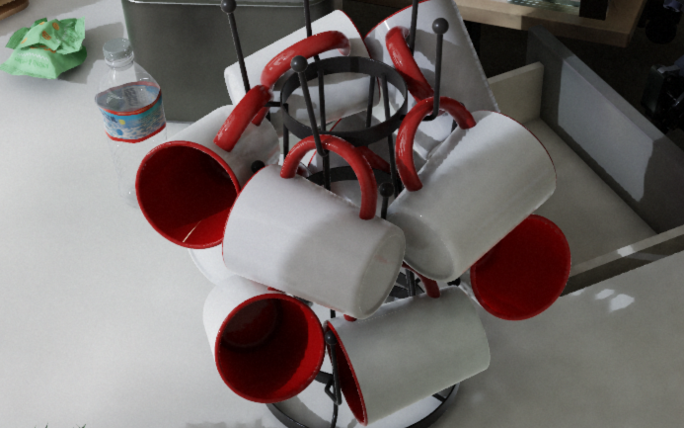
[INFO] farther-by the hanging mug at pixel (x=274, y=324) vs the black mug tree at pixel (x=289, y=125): 14.1 centimeters
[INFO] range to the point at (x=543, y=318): 114.7 centimeters
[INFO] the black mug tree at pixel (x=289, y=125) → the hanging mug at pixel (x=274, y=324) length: 21.6 centimeters
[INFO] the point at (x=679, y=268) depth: 119.0 centimeters
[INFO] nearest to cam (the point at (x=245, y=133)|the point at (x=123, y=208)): the point at (x=245, y=133)
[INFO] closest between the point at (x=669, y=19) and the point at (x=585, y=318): the point at (x=585, y=318)
